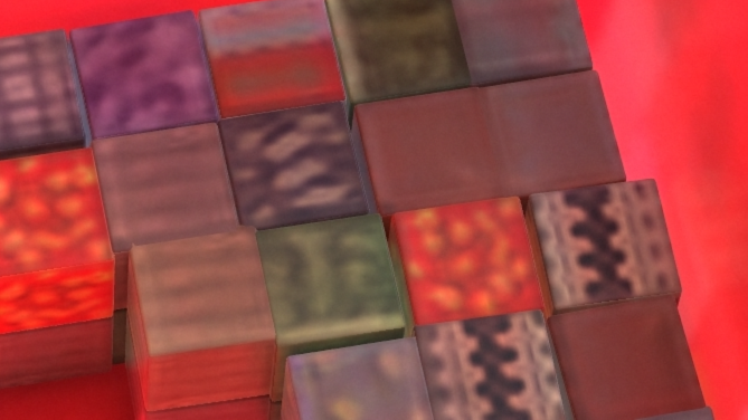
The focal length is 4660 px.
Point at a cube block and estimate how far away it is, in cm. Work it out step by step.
Position in the image: (517, 2)
Opposite edges: (459, 32), (580, 13)
Size in pixels = √((580 - 459)² + (32 - 13)²) = 122 px
Actual size ≈ 1.9 cm
Distance = focal length × actual size / size in pixels = 4660 × 1.9 / 122 = 72.6 cm
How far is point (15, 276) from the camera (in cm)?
71.0
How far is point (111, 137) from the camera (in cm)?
72.2
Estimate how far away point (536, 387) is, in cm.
70.2
